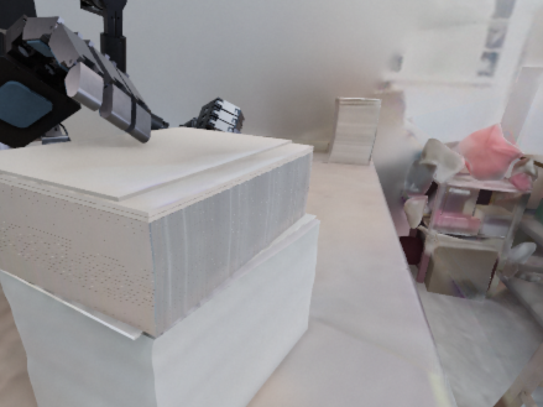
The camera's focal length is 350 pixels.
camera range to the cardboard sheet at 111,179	23.5 centimeters
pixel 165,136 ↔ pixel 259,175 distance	17.5 centimeters
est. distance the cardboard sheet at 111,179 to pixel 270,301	21.9 centimeters
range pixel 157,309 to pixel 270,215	17.8 centimeters
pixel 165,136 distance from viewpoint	43.6 centimeters
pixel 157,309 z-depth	21.0 centimeters
